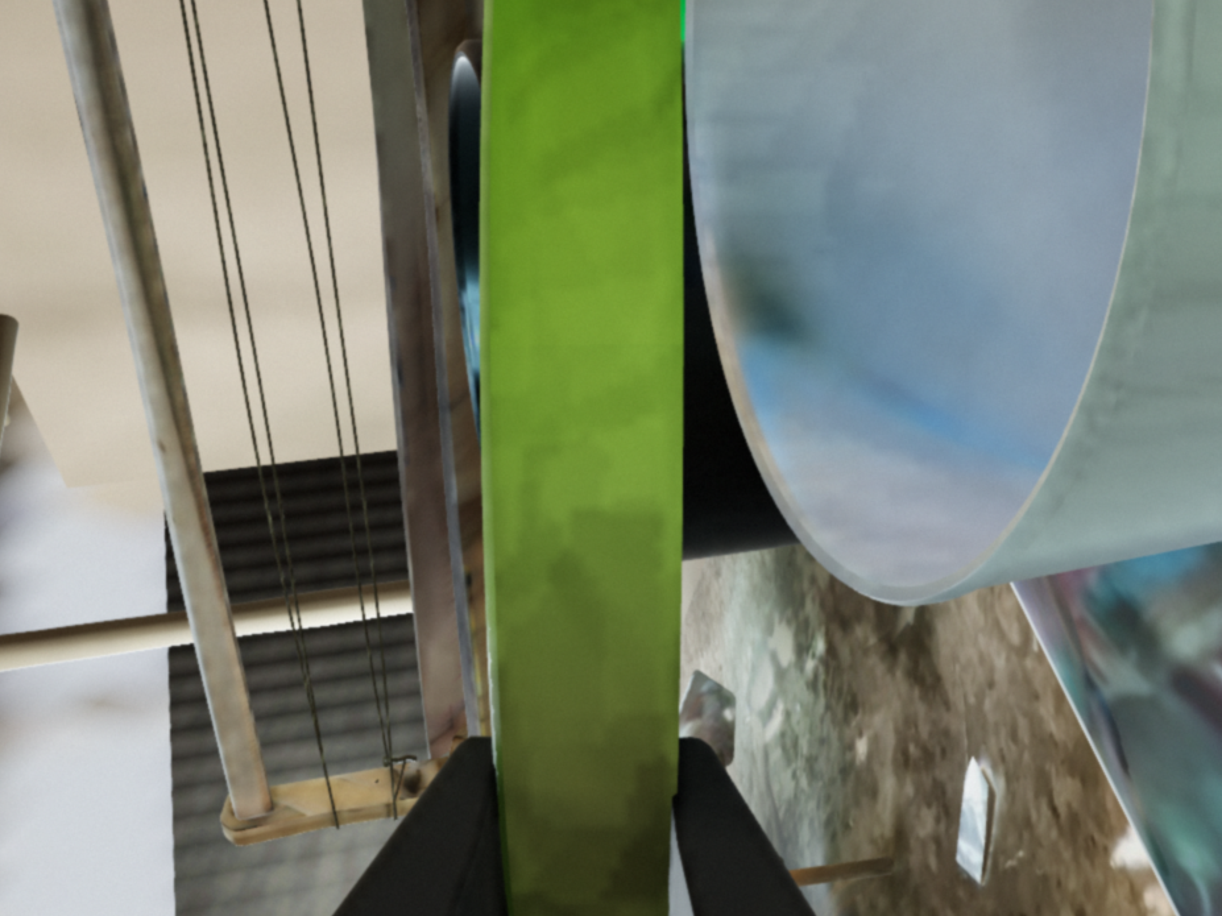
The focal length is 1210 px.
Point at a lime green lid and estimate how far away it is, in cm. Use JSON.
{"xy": [559, 319], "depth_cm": 7.5}
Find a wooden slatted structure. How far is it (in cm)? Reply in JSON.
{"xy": [418, 9], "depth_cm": 48.9}
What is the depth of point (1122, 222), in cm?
23.5
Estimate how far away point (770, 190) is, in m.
0.224
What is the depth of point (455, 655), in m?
0.758
